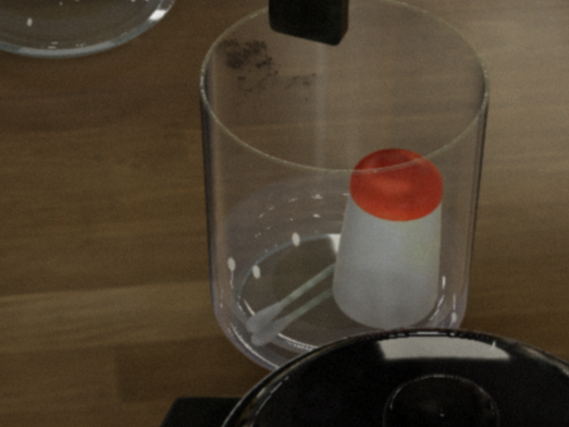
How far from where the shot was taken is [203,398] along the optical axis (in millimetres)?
642

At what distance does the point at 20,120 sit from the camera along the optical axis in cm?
82.6

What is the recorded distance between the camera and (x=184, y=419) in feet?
2.08

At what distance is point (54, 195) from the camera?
0.79 m

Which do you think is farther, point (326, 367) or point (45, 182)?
point (45, 182)

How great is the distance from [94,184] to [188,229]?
0.04 metres

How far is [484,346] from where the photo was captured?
25.08 inches

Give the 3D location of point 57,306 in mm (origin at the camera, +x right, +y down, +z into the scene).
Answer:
(-75, 31, 752)

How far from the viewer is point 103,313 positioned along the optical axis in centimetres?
75.0

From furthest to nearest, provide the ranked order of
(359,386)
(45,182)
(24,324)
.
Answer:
(45,182) → (24,324) → (359,386)

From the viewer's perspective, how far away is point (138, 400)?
2.361 feet

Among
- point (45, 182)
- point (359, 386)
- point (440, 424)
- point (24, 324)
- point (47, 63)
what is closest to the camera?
point (440, 424)

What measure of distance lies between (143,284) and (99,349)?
33mm

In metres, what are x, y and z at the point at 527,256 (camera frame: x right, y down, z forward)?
(0.083, 0.015, 0.771)

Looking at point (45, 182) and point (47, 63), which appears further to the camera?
point (47, 63)

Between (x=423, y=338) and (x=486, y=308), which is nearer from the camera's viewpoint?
(x=423, y=338)

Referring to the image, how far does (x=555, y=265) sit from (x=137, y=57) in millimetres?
187

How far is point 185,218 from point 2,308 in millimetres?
74

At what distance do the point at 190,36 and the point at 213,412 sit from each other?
10.17 inches

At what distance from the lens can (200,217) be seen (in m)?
0.79

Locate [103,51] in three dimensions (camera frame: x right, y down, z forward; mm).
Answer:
(-68, -61, 857)

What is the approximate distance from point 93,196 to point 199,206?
3.8 cm

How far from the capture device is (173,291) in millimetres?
758
